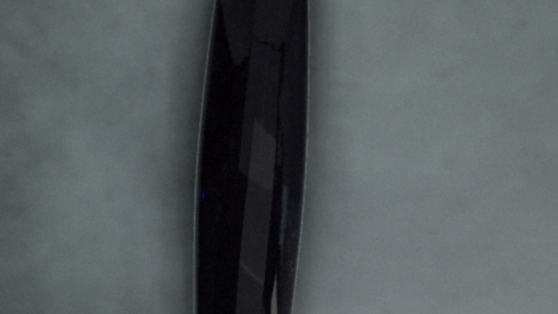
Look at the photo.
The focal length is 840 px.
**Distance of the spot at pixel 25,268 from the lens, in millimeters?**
The camera is 155 millimeters from the spot at pixel 25,268.

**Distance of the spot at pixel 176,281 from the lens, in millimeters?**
The camera is 158 millimeters from the spot at pixel 176,281.

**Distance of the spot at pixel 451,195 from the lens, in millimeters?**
The camera is 152 millimeters from the spot at pixel 451,195.

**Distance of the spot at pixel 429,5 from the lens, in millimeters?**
The camera is 134 millimeters from the spot at pixel 429,5.

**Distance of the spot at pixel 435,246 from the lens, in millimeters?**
The camera is 157 millimeters from the spot at pixel 435,246.

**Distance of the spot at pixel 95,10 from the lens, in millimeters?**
The camera is 132 millimeters from the spot at pixel 95,10.

